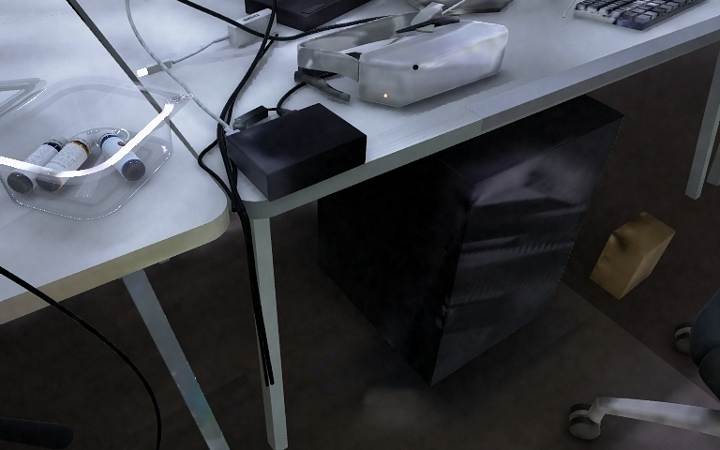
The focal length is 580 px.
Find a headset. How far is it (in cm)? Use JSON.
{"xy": [482, 53], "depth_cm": 77.8}
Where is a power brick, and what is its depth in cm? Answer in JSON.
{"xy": [281, 156], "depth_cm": 59.1}
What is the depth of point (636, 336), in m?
1.397
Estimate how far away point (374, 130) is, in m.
0.704
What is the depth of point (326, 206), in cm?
134.9
